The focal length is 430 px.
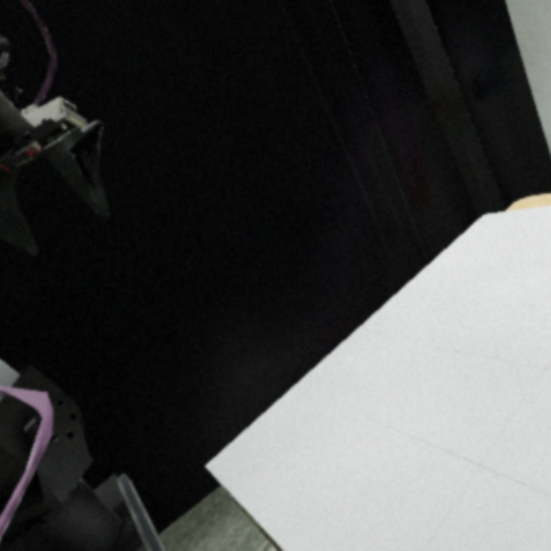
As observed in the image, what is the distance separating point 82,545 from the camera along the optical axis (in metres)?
0.35

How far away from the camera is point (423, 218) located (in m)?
1.58

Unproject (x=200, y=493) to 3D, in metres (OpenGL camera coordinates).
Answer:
(-0.145, -0.575, -1.262)

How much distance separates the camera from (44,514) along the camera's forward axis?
1.132 ft

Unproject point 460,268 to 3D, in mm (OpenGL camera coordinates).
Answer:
(241, 8, -488)

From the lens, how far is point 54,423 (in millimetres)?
362

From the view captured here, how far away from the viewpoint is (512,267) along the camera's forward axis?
1.375ft

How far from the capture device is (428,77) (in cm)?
128.6

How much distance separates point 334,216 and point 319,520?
44.68 inches

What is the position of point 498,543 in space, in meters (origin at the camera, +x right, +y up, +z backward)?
(0.119, -0.139, -0.201)

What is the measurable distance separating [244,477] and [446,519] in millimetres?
196

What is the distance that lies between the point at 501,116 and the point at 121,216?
1.19 m

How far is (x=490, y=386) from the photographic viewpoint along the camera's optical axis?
295mm

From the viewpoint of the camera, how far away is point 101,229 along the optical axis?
1.10 m

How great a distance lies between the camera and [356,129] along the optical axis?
137.9 centimetres
